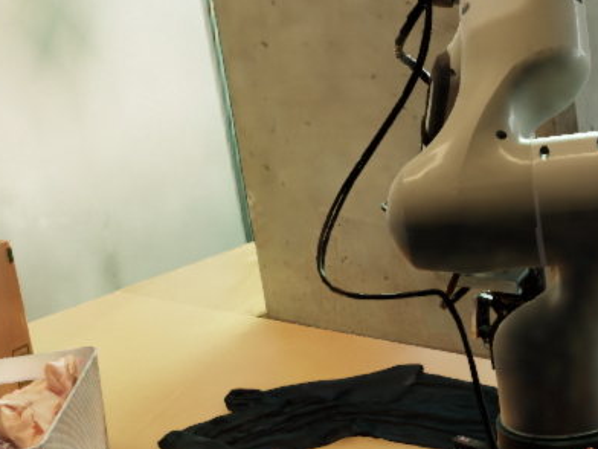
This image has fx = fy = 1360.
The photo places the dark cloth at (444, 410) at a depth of 1.91 m.
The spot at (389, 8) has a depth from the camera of 2.06 m.
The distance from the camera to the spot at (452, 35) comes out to 1.98 m.
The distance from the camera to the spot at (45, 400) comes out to 1.84 m.
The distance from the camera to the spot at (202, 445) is 1.93 m.
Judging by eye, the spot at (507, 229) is 1.12 m from the camera.
